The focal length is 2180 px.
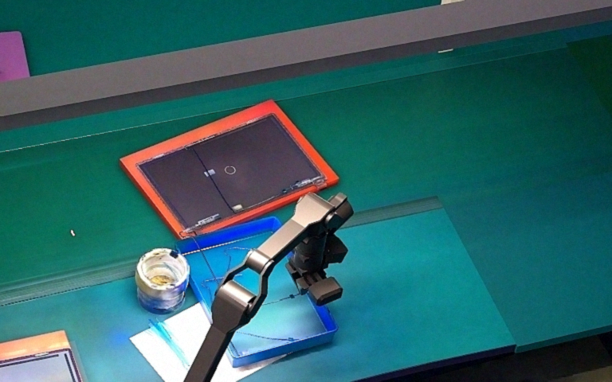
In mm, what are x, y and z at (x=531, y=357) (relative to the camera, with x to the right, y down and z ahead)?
(489, 363, 4729)

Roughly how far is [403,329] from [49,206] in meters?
0.811

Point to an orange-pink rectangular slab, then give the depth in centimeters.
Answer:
(154, 202), 472.6 centimeters

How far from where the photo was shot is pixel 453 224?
4.807 meters

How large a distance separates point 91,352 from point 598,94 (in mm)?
1438

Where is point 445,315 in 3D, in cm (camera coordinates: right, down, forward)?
(29.6, 26.5, 463.0)

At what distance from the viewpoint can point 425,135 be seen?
16.355 feet

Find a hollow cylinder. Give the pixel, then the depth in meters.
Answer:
(180,260), 4.530 meters

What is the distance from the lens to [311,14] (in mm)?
5207

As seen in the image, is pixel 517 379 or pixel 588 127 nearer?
pixel 517 379

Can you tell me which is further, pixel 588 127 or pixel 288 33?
pixel 588 127

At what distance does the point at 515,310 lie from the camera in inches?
183.55

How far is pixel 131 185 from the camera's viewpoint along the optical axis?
4777 mm

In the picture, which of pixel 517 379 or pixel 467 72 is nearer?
pixel 517 379

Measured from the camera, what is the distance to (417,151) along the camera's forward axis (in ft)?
16.236

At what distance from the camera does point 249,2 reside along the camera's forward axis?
17.092 ft

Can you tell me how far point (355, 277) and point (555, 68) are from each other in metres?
0.857

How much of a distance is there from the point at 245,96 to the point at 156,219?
0.433 meters

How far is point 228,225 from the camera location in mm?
4710
